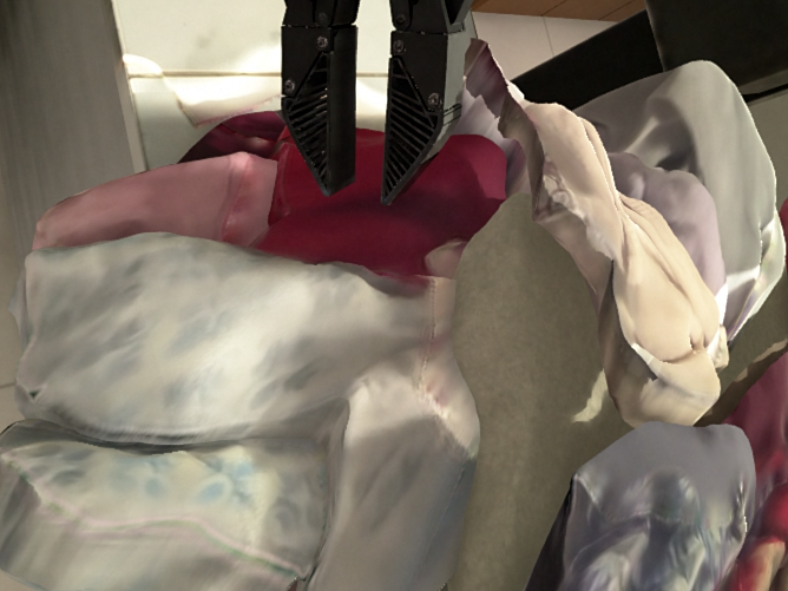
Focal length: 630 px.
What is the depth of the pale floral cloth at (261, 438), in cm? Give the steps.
Actual span ≈ 19.2 cm
Endpoints: (14, 398), (474, 473)
Span in the image = √((474 - 14)² + (473 - 398)²) = 466 px
Distance from the camera = focal length · actual span / span in the image = 630 · 19.2 / 466 = 26.0 cm
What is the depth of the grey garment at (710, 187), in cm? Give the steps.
Actual span ≈ 11.2 cm
Endpoints: (640, 79), (774, 285)
Span in the image = √((774 - 640)² + (285 - 79)²) = 246 px
Distance from the camera = focal length · actual span / span in the image = 630 · 11.2 / 246 = 28.7 cm
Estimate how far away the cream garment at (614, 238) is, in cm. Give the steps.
Actual span ≈ 13.0 cm
Endpoints: (556, 102), (694, 422)
Span in the image = √((694 - 556)² + (422 - 102)²) = 348 px
Distance from the camera = focal length · actual span / span in the image = 630 · 13.0 / 348 = 23.5 cm
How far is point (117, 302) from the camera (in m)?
0.268
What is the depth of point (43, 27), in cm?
77.2
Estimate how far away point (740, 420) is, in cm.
24.2
